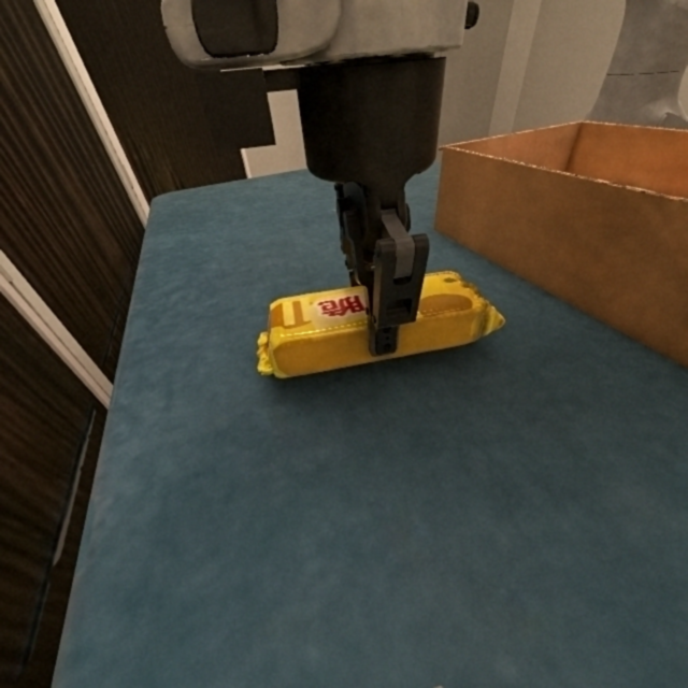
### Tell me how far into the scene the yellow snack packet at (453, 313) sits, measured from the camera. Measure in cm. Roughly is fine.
Along the camera's viewing axis, the yellow snack packet at (453, 313) is 24 cm out.

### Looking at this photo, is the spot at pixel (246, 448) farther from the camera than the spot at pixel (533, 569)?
Yep

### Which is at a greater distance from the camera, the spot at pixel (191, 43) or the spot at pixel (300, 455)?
From the camera's viewpoint, the farther of the spot at pixel (191, 43) and the spot at pixel (300, 455) is the spot at pixel (300, 455).

